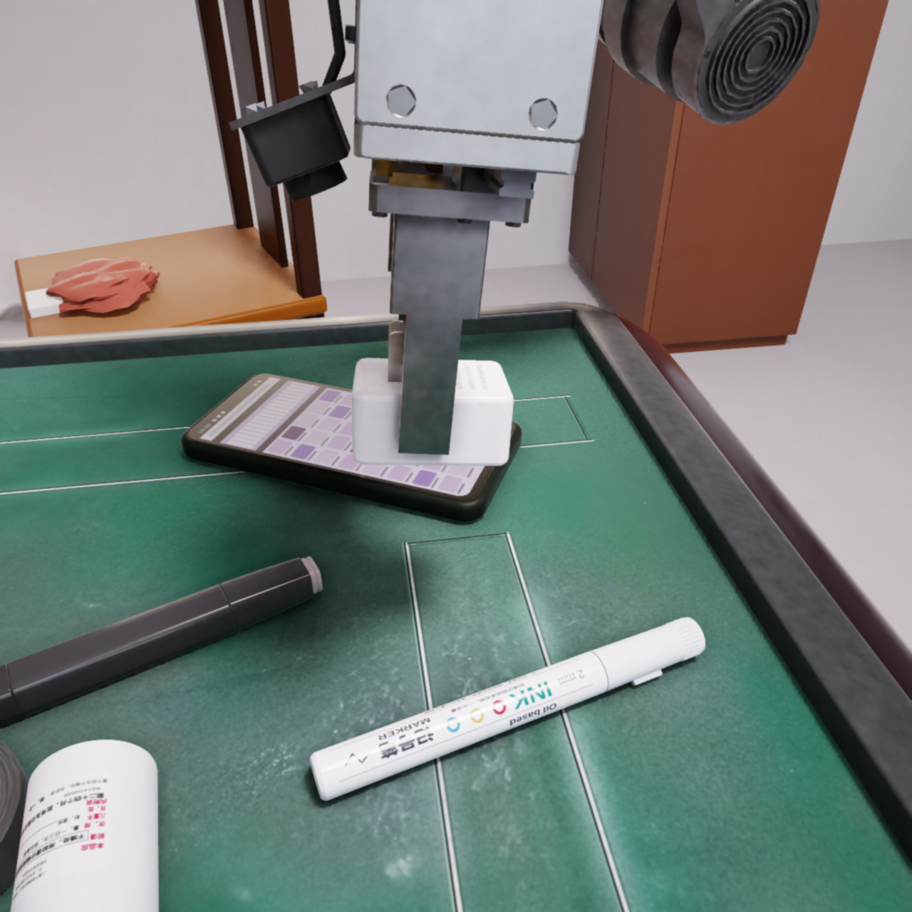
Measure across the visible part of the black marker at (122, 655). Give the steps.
Real span ≈ 2.0 cm
Opposite edges: (111, 624), (130, 674)
Span in the image = √((130 - 111)² + (674 - 624)²) = 53 px
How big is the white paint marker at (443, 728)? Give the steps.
Real span ≈ 10.2 cm
Opposite edges: (314, 779), (603, 667)
Span in the image = √((603 - 314)² + (779 - 667)²) = 310 px
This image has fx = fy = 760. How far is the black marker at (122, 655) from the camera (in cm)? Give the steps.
Depth = focal length · real span / span in the image = 760 · 2.0 / 53 = 28.7 cm
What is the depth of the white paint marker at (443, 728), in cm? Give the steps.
Depth = focal length · real span / span in the image = 760 · 10.2 / 310 = 25.0 cm
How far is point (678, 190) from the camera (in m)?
1.818
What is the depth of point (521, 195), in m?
0.151
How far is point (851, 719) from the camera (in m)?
0.248
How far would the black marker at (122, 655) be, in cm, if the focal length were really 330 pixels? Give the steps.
Depth = focal length · real span / span in the image = 330 · 2.0 / 53 = 12.5 cm
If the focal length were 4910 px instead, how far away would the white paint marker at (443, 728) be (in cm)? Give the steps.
Depth = focal length · real span / span in the image = 4910 · 10.2 / 310 = 161.6 cm
